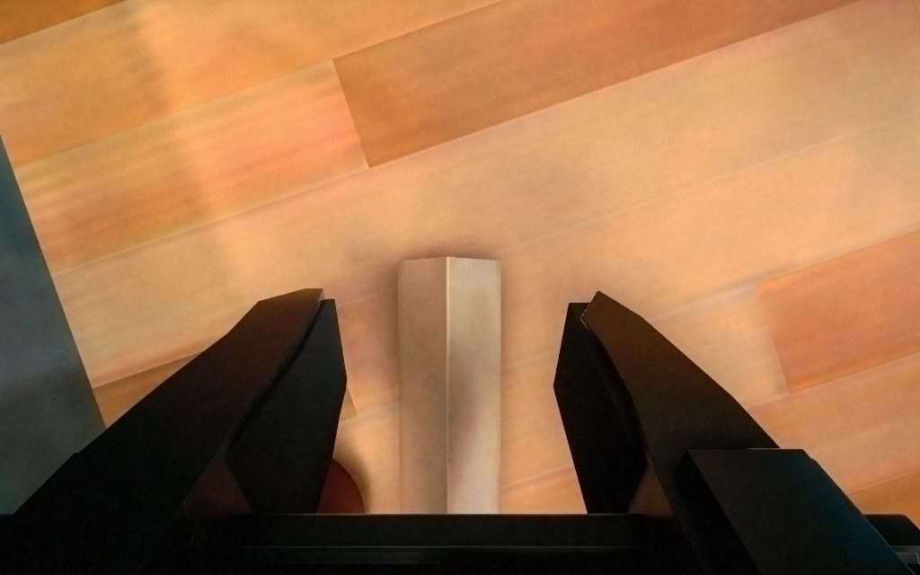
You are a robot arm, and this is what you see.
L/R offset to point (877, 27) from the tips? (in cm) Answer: The side offset from the fingertips to point (877, 27) works out to 10.7 centimeters to the right.
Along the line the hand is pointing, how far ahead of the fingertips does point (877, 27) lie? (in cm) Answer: The approach depth from the fingertips to point (877, 27) is about 5.4 centimeters.
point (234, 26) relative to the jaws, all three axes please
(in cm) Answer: My fingers reach point (234, 26) once I move 5.5 centimeters to the left, 5.5 centimeters up and 5.5 centimeters forward.
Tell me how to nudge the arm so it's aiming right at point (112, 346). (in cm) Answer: For the TCP to aim directly at point (112, 346), the required in-plane correction is 8.9 centimeters to the left and 1.6 centimeters down.
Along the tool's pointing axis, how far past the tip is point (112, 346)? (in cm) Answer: The approach depth from the fingertips to point (112, 346) is about 1.5 centimeters.
